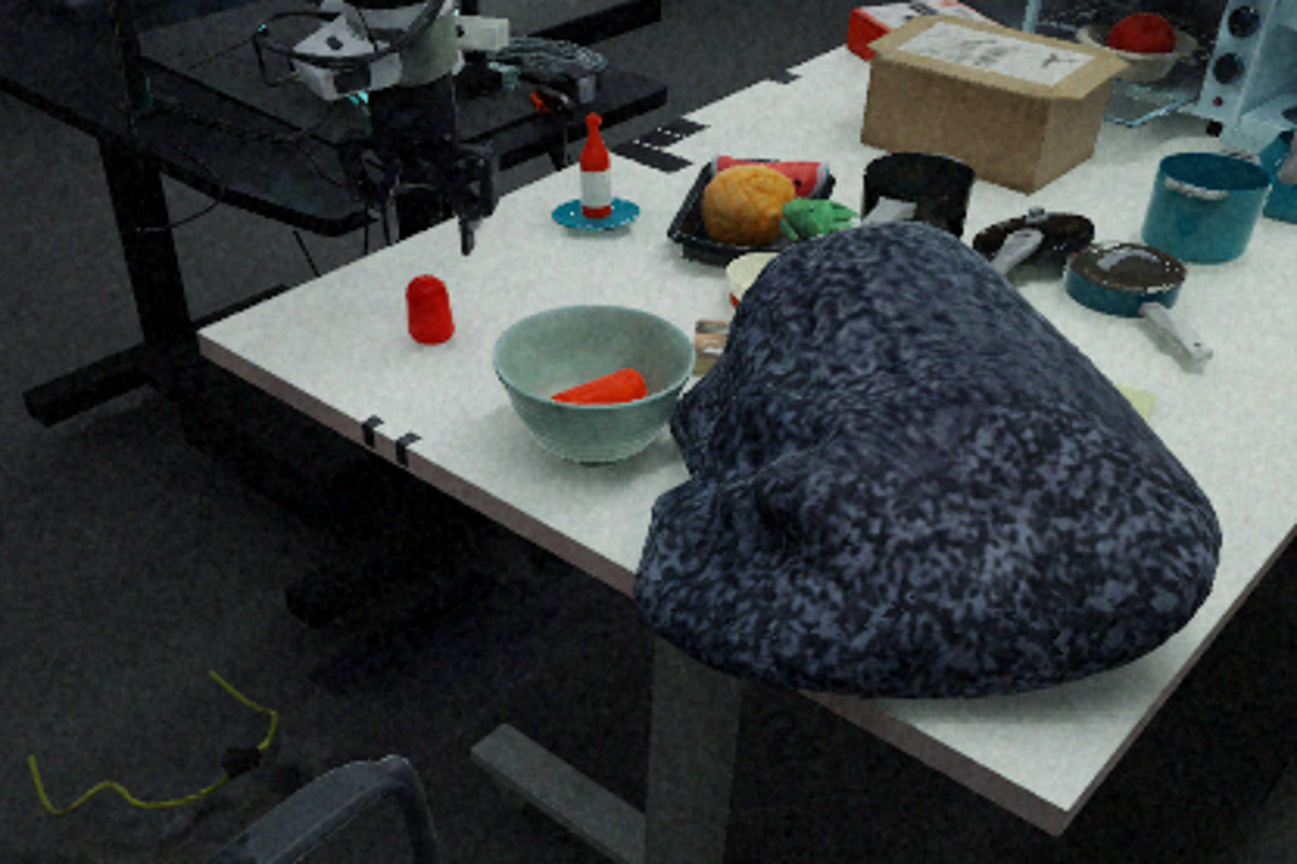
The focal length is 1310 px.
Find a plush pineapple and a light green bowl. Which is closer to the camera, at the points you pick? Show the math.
Plush pineapple: at (731, 201), depth ≈ 137.7 cm
Light green bowl: at (562, 363), depth ≈ 114.7 cm
Compare the depths: 114.7 < 137.7
Answer: light green bowl
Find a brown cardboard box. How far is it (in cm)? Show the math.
Pixel: (999, 113)
Edges: (870, 78), (1100, 130)
Size in pixels = sqrt((1100 - 870)^2 + (130 - 78)^2) = 236 px
Real size ≈ 28.1 cm
Distance = focal length * real size / size in pixels = 1310 * 28.1 / 236 = 156.0 cm
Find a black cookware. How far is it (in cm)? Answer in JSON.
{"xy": [1046, 238], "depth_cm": 135.1}
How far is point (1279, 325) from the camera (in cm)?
129.0
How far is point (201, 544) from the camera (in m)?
2.273
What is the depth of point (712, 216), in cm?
140.5
